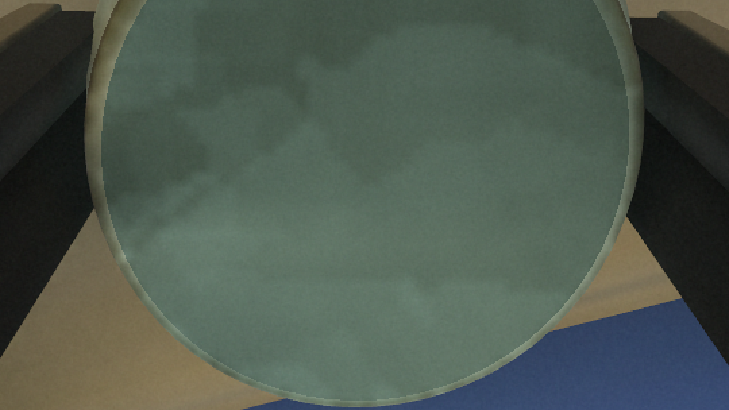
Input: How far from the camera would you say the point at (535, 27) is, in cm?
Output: 9.2 centimetres.
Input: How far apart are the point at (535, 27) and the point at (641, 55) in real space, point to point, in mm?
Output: 20 millimetres.
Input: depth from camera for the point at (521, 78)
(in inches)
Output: 3.7 inches.
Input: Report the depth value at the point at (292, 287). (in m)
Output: 0.102 metres.
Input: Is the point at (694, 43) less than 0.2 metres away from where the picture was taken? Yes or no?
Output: Yes.
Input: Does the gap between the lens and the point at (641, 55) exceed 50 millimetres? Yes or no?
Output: Yes.
